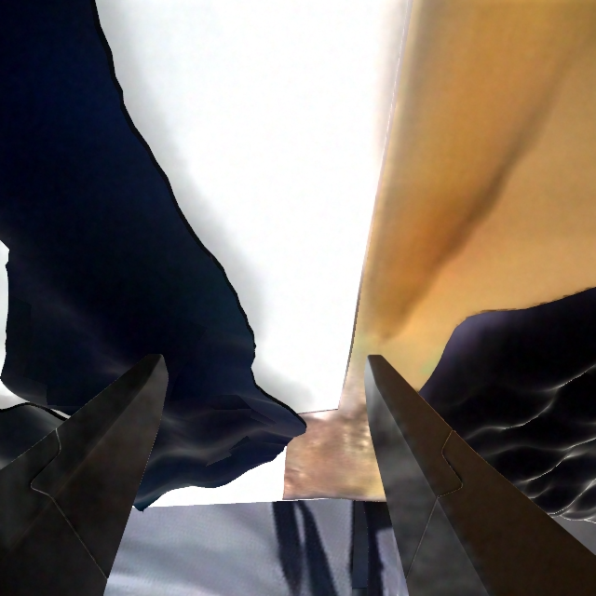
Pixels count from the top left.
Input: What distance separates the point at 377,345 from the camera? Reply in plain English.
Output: Along the camera's viewing axis, the point at 377,345 is 16.9 cm out.
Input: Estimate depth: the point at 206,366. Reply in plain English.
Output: The point at 206,366 appears at a camera distance of 16.6 cm.
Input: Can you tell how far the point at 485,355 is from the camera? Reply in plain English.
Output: In camera coordinates, the point at 485,355 has a depth of 16.9 cm.
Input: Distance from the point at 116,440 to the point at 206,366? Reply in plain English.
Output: The distance separating the point at 206,366 and the point at 116,440 is roughly 6.3 cm.
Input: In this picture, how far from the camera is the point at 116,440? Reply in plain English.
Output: Relative to the camera, the point at 116,440 sits at a depth of 10.4 cm.
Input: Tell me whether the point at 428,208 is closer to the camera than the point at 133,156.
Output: no
